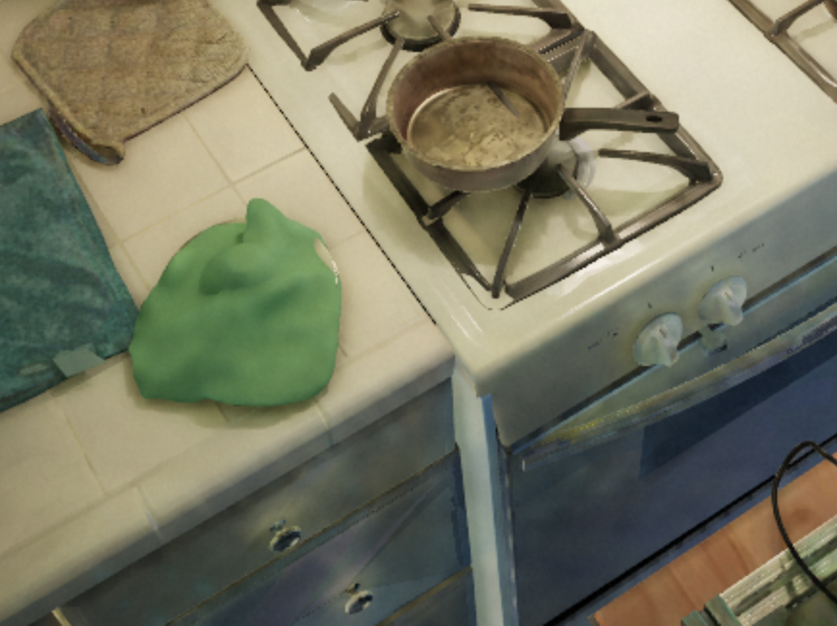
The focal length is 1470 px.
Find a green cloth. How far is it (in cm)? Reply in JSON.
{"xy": [282, 313], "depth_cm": 126.0}
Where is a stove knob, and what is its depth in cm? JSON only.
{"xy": [724, 301], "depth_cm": 136.1}
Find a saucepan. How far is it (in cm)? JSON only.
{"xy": [490, 145], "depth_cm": 138.0}
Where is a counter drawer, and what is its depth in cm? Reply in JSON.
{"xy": [203, 553], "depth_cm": 127.2}
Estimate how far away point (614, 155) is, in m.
1.37
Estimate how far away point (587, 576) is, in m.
1.73
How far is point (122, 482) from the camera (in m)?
1.20
